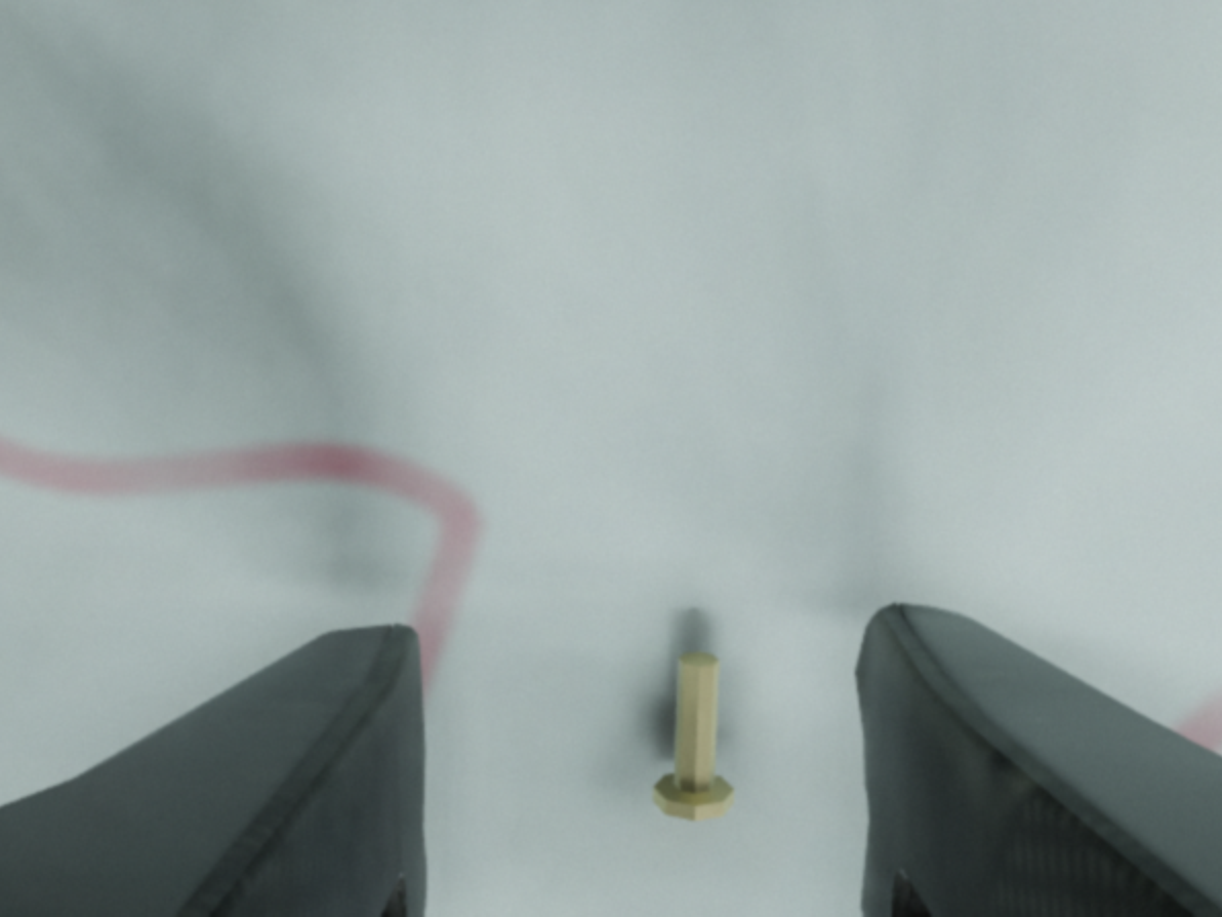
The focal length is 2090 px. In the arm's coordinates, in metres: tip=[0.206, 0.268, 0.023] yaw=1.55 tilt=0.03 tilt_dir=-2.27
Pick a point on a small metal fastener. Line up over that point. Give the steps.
Small metal fastener: pixel (700, 696)
Going straight down, the gripper lands at: (640, 623)
Offset right in the image ≈ 0.004 m
Offset up in the image ≈ -0.003 m
Image right, in the arm's axes = (cos(yaw), sin(yaw)) = (cos(1.55), sin(1.55)) = (0.021, 1.000)
Image up, in the arm's axes = (-sin(yaw), cos(yaw)) = (-1.000, 0.021)
Move = offset right × image right + offset up × image up = 0.004 × (0.021, 1.000) + (-0.003) × (-1.000, 0.021) = (0.003, 0.004) m
Goal = tip + move = (0.206, 0.268) + (0.003, 0.004) = (0.209, 0.272) m
Distance to move = √(0.003² + 0.004²) = 0.005 m
Lined up already (within 0.02 m)? 0.005 < 0.02, so yes
